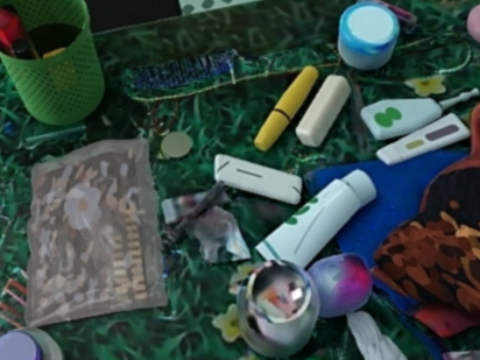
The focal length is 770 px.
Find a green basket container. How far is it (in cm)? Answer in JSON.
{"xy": [43, 41], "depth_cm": 69.7}
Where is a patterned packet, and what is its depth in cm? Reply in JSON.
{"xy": [82, 239], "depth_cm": 62.5}
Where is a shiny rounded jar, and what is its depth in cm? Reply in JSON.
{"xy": [266, 309], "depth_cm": 53.7}
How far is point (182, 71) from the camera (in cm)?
72.1
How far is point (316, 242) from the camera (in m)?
0.61
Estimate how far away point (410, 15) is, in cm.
73.6
